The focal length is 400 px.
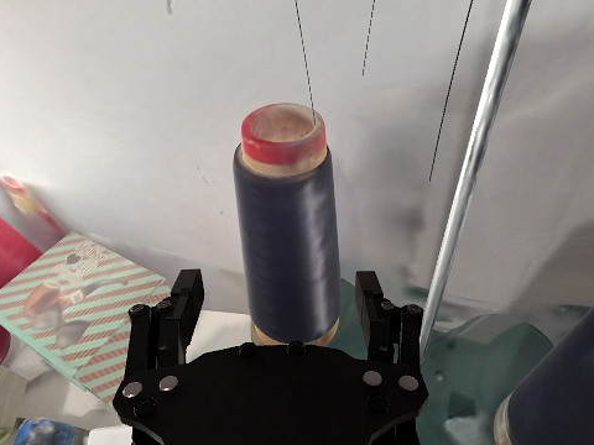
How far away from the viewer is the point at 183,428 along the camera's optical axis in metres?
0.105

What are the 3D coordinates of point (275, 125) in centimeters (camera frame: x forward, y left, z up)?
(20.5, 1.1, 5.0)

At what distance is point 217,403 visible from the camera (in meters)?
0.111

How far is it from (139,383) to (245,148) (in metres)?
0.109

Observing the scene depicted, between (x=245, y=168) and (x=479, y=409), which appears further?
(x=479, y=409)

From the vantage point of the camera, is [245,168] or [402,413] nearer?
[402,413]

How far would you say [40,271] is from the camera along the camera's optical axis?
14.37 inches

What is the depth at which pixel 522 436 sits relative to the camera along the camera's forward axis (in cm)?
21.0

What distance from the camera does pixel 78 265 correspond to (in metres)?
0.366

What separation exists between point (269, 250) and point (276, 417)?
111 millimetres

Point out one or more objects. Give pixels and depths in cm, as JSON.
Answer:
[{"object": "dark navy thread cone", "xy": [275, 246], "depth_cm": 20.8}]

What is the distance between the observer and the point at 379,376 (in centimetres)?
11.7

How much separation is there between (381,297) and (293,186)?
0.206ft

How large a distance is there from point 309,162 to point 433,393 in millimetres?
184

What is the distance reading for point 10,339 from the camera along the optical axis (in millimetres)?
422

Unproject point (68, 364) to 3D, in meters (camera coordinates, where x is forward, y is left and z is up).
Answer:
(0.299, 0.173, -0.107)

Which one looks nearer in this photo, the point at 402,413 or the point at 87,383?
the point at 402,413

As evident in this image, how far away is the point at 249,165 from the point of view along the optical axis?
18.8cm
